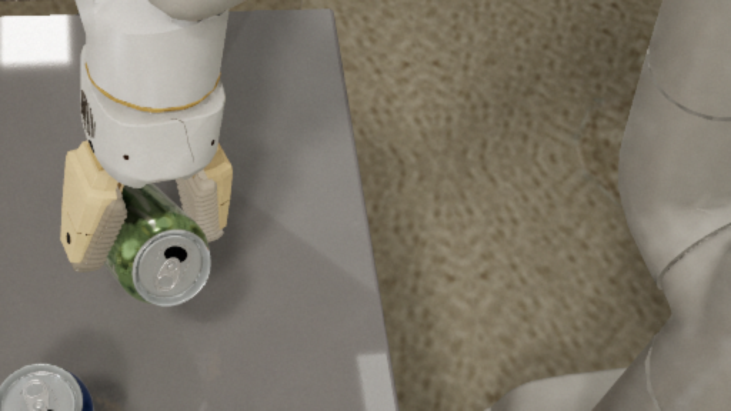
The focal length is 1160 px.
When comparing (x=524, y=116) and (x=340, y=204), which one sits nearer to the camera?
(x=340, y=204)

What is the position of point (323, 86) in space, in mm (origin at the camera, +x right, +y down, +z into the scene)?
(-38, -107, 1037)

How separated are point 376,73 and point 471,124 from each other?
0.20 m

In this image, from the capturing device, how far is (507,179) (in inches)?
80.99

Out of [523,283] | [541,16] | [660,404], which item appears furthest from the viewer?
[541,16]

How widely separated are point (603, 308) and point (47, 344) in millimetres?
1249

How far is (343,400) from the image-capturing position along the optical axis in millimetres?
888

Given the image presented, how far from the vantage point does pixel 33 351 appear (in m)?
0.87

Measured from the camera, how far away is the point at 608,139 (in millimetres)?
2133

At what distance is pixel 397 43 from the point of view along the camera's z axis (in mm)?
2180

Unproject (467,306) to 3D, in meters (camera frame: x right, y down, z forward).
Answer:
(0.169, 0.166, 1.917)

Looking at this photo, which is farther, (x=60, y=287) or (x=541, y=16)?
(x=541, y=16)

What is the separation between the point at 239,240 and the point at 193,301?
2.61 inches

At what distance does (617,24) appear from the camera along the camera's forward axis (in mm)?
2279

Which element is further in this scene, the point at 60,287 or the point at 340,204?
the point at 340,204

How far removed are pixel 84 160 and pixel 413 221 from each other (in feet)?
4.19

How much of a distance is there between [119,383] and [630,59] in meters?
1.59

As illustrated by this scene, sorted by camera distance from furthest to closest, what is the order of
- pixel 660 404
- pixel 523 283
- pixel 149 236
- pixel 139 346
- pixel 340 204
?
pixel 523 283
pixel 660 404
pixel 340 204
pixel 139 346
pixel 149 236

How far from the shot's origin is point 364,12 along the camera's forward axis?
2209 mm

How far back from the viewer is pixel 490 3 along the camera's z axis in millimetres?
2263

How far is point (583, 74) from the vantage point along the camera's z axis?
2.20 meters

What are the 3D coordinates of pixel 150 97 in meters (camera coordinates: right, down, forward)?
(-0.123, -0.062, 0.665)

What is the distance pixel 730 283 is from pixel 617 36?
1376mm
